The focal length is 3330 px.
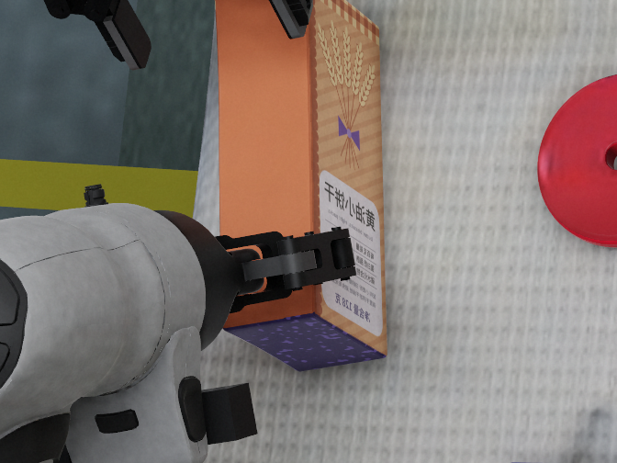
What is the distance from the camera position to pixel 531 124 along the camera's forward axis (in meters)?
1.799

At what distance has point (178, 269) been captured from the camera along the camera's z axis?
1554mm

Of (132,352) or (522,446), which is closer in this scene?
(132,352)

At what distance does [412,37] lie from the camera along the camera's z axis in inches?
72.71

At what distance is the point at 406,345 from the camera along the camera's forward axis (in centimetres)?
179.3

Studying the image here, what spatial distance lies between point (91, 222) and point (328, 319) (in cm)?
23.5

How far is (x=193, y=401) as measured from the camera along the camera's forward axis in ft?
5.158

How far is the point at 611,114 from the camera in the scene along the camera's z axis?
1.763 m

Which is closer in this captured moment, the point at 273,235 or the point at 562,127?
the point at 273,235

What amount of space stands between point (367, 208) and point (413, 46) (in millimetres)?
103

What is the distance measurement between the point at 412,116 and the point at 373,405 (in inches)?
6.46

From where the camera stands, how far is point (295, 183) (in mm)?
1746

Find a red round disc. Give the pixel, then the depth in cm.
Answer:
[604, 210], 174.9 cm

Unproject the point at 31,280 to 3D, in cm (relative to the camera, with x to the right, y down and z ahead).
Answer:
(-12.0, 2.1, 143.9)

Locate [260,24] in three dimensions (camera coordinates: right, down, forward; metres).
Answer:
(-0.026, -0.111, 1.785)

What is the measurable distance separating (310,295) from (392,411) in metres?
0.099

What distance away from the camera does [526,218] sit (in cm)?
178.3

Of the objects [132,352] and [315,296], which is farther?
[315,296]
